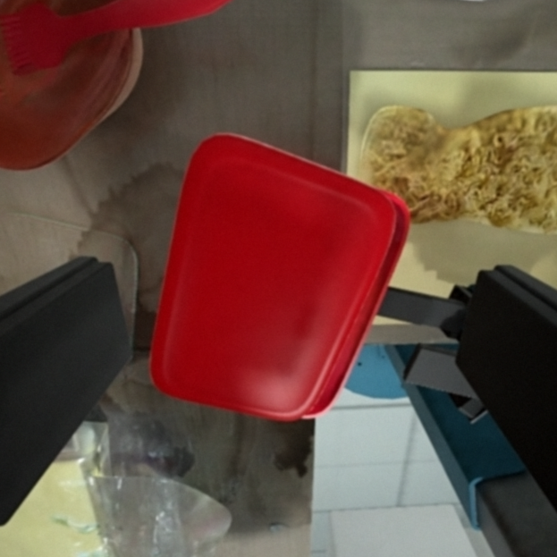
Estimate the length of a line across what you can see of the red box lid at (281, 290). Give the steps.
Real size ≈ 11.3 cm
Endpoints: (169, 253), (357, 316)
Size in pixels = √((357 − 169)² + (316 − 253)²) = 198 px
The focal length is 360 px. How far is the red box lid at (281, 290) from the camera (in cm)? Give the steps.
Depth = focal length × real size ÷ size in pixels = 360 × 11.3 ÷ 198 = 20.5 cm
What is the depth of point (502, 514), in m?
0.510
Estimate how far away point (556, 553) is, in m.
0.454
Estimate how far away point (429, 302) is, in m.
0.272
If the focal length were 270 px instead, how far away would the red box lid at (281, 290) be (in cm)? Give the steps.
Depth = focal length × real size ÷ size in pixels = 270 × 11.3 ÷ 198 = 15.4 cm
